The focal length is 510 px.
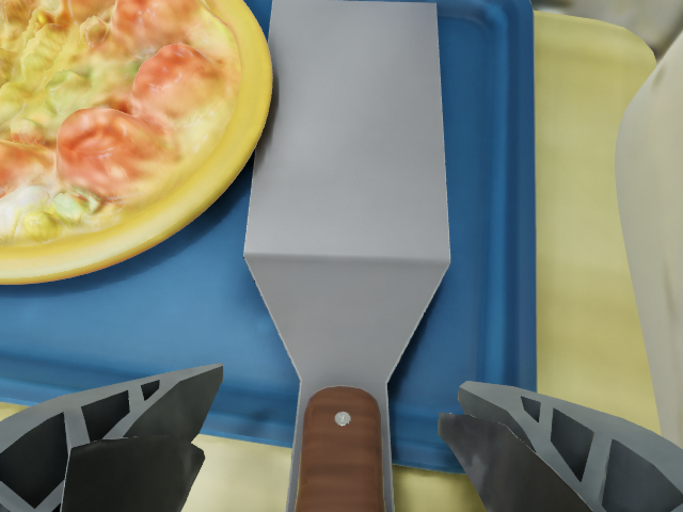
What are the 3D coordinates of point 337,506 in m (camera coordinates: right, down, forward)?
(-0.001, 0.054, 0.111)

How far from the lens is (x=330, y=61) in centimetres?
22.6

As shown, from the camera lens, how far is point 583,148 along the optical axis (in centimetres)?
21.6

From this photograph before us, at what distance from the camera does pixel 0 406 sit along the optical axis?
170mm

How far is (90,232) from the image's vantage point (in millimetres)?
179

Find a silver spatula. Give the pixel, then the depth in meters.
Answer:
[367, 216], 0.196 meters

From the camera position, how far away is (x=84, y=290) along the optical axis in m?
0.18

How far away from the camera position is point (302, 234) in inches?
7.60

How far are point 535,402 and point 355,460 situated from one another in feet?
0.14

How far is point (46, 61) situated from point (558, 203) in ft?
0.69

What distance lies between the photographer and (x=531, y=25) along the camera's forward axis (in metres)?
0.22

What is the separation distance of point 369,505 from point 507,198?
0.402 ft

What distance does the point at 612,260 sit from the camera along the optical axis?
0.19 meters

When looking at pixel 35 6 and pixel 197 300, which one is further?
pixel 35 6

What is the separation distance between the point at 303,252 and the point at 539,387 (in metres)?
0.10

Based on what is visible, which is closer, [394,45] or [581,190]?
[581,190]

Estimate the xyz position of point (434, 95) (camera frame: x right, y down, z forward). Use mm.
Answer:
(40, -68, 219)

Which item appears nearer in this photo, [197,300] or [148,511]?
[148,511]
